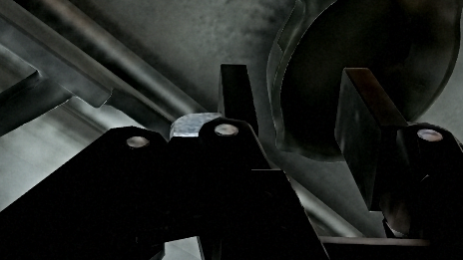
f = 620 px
Is it a move to the right to line the TCP up with the small black skillet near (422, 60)? Yes
How far away along the pointing direction is the small black skillet from the gripper fingertips? 5 in
